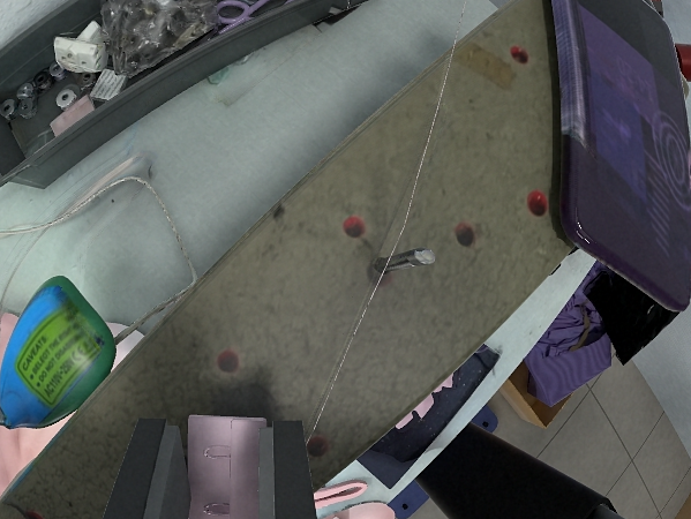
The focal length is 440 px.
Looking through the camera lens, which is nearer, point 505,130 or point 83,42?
point 505,130

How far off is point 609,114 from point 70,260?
0.428m

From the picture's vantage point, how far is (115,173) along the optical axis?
379 mm

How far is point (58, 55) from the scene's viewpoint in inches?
13.37

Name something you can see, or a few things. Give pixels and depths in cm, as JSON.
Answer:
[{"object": "phone", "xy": [615, 37], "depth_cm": 16.0}, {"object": "gooseneck lamp", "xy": [40, 395], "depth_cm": 13.1}, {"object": "crumpled plastic bag", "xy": [152, 36], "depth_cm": 35.5}]

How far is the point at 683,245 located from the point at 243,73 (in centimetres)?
40.1

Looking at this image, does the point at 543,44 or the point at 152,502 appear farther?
the point at 543,44

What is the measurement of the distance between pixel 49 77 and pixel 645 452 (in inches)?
79.95

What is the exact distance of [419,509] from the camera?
1.152m

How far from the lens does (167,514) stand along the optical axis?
6.8 centimetres

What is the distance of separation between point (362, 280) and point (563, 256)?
81mm

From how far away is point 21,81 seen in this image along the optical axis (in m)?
0.353

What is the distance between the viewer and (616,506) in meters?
1.301

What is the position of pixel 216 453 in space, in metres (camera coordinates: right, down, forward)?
(-0.031, 0.048, 0.097)

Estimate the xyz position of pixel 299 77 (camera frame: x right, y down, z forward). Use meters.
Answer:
(-0.041, -0.188, 0.424)

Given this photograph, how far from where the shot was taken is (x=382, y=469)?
1.281ft

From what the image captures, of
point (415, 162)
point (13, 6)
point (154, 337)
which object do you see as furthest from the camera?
point (13, 6)

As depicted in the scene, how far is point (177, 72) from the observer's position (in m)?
0.354
